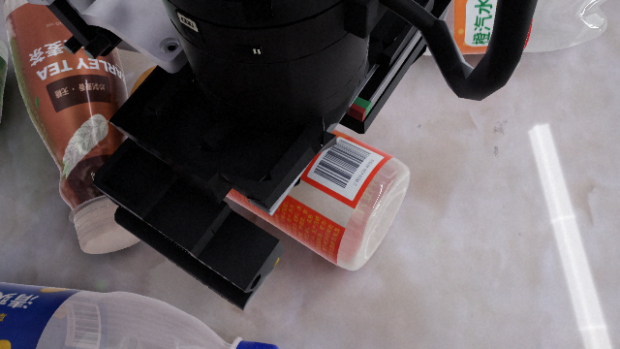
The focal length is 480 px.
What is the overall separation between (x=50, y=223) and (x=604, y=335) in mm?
303

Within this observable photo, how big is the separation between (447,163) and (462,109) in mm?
39

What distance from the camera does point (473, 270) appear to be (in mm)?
251

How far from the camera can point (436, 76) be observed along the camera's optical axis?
0.30m

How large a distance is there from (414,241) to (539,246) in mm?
65

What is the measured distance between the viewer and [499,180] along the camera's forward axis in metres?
0.27

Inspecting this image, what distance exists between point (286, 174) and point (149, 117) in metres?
0.05

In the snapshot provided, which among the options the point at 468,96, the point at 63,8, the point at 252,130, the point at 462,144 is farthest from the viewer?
the point at 462,144

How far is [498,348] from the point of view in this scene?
234 mm

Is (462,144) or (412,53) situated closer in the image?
(412,53)

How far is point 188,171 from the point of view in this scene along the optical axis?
14.3cm

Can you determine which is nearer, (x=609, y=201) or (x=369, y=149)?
(x=369, y=149)

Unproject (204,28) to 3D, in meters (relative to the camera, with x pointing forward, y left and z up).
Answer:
(0.111, 0.024, 0.034)

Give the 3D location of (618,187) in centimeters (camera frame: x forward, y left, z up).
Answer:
(26.3, -16.9, -0.7)

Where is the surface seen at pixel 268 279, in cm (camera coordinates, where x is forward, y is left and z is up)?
(25.8, 2.2, -5.6)

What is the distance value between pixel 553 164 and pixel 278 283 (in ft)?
0.55

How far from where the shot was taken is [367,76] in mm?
161

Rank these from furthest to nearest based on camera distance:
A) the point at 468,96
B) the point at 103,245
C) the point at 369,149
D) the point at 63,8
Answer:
the point at 103,245, the point at 369,149, the point at 63,8, the point at 468,96

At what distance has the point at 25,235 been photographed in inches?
11.10

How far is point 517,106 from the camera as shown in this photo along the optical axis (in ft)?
0.95

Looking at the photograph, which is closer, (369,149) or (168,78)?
(168,78)

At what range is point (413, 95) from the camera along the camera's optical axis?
11.82 inches
